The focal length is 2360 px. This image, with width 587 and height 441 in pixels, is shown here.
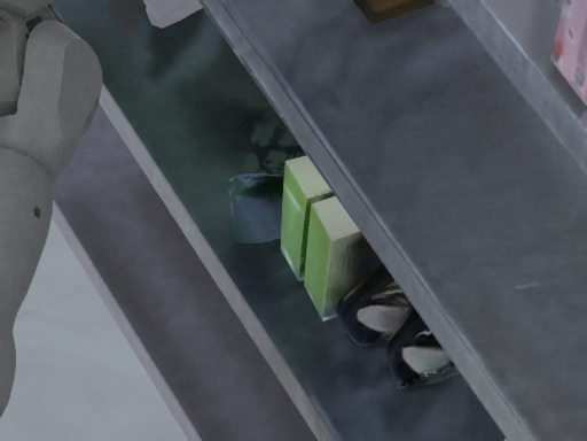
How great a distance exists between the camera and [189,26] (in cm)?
265.9

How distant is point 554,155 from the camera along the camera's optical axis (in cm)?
209.9

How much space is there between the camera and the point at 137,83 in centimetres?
260.2

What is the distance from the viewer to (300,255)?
7.907 ft

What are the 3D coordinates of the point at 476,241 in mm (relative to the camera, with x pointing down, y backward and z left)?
(18, -2033, -158)

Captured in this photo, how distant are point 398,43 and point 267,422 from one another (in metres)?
0.73

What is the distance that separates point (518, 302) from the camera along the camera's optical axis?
1995 mm

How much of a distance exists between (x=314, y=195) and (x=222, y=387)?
1.701 feet

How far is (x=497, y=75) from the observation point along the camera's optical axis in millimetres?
2154

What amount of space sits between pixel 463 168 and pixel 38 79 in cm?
38.8

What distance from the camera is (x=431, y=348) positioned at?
233.6cm

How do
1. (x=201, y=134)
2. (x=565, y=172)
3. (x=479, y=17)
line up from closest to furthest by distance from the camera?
(x=479, y=17) → (x=565, y=172) → (x=201, y=134)

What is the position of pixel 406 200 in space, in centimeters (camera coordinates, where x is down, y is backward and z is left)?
(-1.8, -205.5, -9.8)

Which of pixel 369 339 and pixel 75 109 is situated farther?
pixel 369 339

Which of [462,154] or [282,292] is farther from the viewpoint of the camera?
[282,292]

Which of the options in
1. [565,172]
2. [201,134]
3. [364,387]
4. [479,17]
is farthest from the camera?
[201,134]

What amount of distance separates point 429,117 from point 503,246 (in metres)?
0.15

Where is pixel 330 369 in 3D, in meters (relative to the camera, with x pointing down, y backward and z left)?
(0.150, -2.384, -0.038)

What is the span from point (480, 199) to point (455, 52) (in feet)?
0.57

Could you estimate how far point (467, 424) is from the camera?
2354 mm

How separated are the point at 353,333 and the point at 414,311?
0.279 ft

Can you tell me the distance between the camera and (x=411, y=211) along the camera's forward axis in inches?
80.63

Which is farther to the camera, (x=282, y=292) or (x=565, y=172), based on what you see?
(x=282, y=292)
